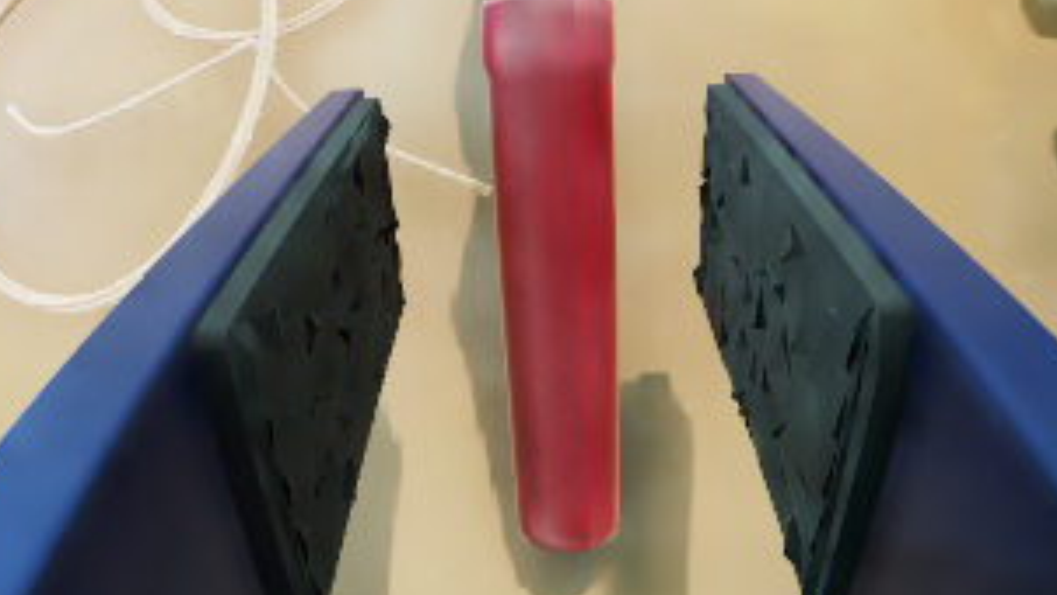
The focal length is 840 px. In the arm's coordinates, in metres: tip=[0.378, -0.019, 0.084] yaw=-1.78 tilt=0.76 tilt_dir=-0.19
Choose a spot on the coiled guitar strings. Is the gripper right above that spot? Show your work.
Coiled guitar strings: at (264, 43)
Where the gripper would land: (551, 237)
Gap right in the picture ≈ -0.046 m
Gap up in the picture ≈ 0.041 m
Picture right, in the arm's axes = (cos(yaw), sin(yaw)) = (cos(-1.78), sin(-1.78)) = (-0.208, -0.978)
Picture up, in the arm's axes = (-sin(yaw), cos(yaw)) = (0.978, -0.208)
Move = gap right * picture right + gap up * picture up = -0.046 * (-0.208, -0.978) + 0.041 * (0.978, -0.208) = (0.050, 0.036) m
Target = tip + move = (0.378, -0.019) + (0.050, 0.036) = (0.428, 0.017) m
Length of the move = sqrt(0.050^2 + 0.036^2) = 0.062 m
Lined up (within 0.02 m)? 0.062 >= 0.02, so no
